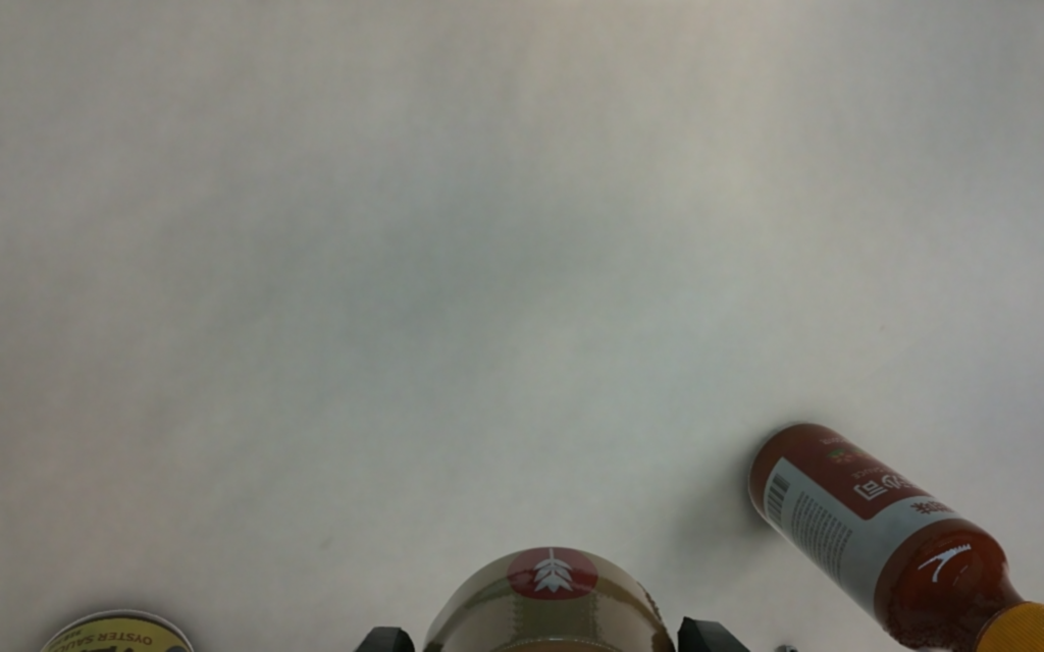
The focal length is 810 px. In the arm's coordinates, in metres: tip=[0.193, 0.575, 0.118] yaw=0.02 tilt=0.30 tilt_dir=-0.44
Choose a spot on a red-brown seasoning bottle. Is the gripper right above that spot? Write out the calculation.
Red-brown seasoning bottle: pixel (951, 583)
Going straight down, the gripper lands at: (382, 303)
Gap right in the image ≈ 0.169 m
Gap up in the image ≈ -0.082 m
Image right, in the arm's axes = (cos(yaw), sin(yaw)) = (cos(0.02), sin(0.02)) = (1.000, 0.020)
Image up, in the arm's axes = (-sin(yaw), cos(yaw)) = (-0.020, 1.000)
Move = gap right × image right + gap up × image up = 0.169 × (1.000, 0.020) + (-0.082) × (-0.020, 1.000) = (0.171, -0.079) m
Goal = tip + move = (0.193, 0.575) + (0.171, -0.079) = (0.364, 0.496) m
Distance to move = √(0.171² + (-0.079)²) = 0.188 m
Lined up (within 0.02 m)? 0.188 ≥ 0.02, so no
